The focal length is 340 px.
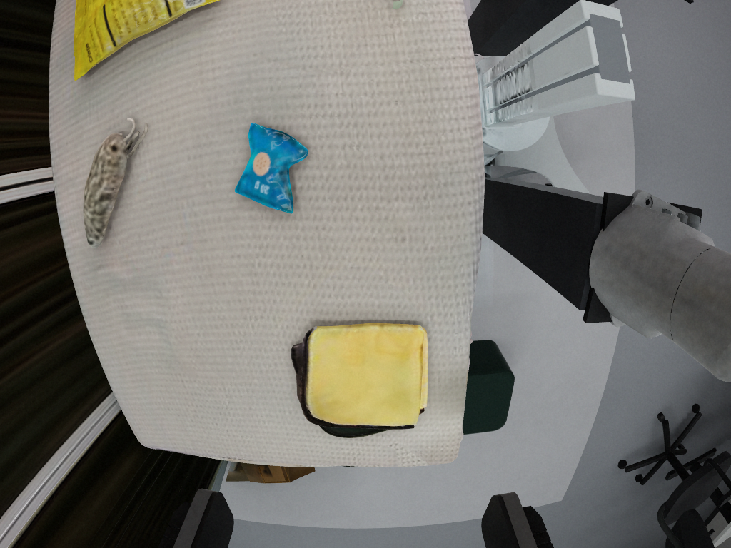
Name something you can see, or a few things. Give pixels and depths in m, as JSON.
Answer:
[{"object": "small blue snack packet", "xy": [263, 177], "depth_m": 0.335}]

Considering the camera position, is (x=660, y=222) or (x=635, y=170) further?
(x=635, y=170)

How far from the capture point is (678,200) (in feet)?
3.159

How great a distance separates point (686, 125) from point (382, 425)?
61.85 inches

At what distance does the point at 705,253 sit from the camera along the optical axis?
20.9 centimetres

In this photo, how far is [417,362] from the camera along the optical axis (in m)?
0.394

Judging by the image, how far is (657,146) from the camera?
910 millimetres

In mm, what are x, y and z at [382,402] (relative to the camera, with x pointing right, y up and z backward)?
(22, -160, -406)

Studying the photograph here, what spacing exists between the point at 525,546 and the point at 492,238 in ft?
2.495

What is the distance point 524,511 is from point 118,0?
0.541 metres

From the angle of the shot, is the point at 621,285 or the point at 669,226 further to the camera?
the point at 621,285

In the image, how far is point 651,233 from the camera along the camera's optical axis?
0.926ft

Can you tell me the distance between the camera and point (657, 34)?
75.6 cm

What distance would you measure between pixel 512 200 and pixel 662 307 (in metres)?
0.424

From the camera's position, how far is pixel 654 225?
282 millimetres

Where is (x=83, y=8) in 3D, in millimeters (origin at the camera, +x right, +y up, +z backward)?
(-383, 361, -251)

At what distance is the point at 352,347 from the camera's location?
389 millimetres

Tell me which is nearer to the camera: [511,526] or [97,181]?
[511,526]
